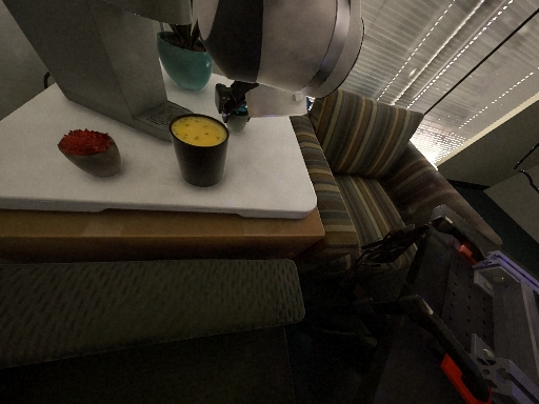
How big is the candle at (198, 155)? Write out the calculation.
Actual span ≈ 12.8 cm
Edge pixels: (198, 113), (198, 187)
Apparent span = 187 − 113 = 74 px
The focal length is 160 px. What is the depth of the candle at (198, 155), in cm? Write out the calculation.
Distance = focal length × actual span ÷ apparent span = 160 × 12.8 ÷ 74 = 27.7 cm
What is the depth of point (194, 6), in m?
0.723
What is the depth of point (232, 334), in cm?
39.7
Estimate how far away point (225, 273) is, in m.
0.294
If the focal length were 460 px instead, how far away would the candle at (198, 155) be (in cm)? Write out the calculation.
Distance = focal length × actual span ÷ apparent span = 460 × 12.8 ÷ 74 = 79.6 cm
